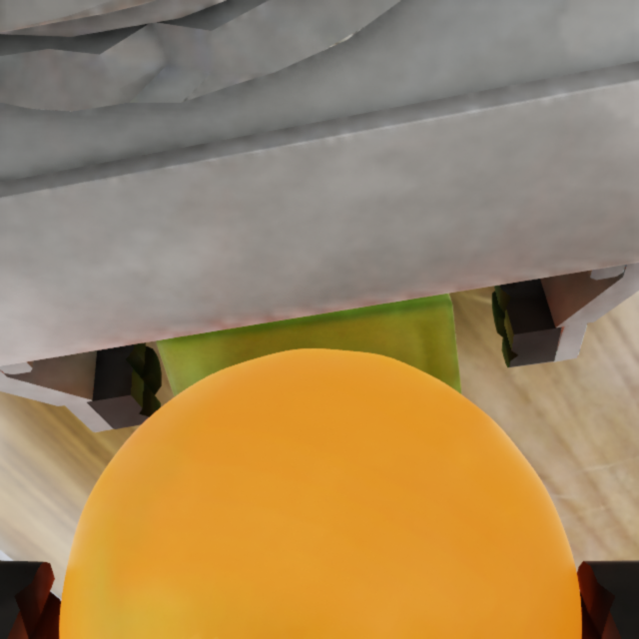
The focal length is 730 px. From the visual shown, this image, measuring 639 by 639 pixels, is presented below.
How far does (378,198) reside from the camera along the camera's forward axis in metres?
0.09

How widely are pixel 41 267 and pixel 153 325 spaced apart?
0.02 meters

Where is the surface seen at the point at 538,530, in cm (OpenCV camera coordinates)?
(2.8, 2.7, 9.3)

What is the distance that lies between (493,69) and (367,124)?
0.01m

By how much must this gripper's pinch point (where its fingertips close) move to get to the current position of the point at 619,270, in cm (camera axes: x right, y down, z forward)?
(5.2, -4.9, 1.3)

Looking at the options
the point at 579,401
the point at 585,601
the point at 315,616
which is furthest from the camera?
the point at 579,401

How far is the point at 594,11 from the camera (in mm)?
76

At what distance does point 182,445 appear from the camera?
0.304ft

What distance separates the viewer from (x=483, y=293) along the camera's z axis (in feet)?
0.63

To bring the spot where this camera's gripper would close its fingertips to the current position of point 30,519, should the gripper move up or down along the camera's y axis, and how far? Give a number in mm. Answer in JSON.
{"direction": "down", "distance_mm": 23}

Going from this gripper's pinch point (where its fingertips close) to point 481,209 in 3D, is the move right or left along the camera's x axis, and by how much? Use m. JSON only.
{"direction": "right", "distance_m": 0.022}

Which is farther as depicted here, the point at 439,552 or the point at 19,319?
the point at 19,319

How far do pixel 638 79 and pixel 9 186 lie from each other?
0.07 meters

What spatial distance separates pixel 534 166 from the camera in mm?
90

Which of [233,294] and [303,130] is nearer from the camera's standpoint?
[303,130]

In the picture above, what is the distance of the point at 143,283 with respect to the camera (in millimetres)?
103

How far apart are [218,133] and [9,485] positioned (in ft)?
0.58

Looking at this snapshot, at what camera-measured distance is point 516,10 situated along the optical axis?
7.5 cm

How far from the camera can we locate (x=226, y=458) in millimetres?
88

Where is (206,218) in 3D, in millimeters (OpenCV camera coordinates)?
(-15, -13, 93)

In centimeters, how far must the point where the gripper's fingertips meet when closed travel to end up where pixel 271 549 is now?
3.5

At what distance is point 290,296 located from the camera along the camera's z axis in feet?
0.36

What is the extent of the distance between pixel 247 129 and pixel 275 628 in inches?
2.20

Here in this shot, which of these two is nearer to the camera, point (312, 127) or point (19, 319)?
point (312, 127)

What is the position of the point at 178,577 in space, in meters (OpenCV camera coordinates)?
(-0.016, 0.029, 0.082)

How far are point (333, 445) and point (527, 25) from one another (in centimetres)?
5.2

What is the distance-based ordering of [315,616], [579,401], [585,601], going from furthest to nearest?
[579,401] → [585,601] → [315,616]
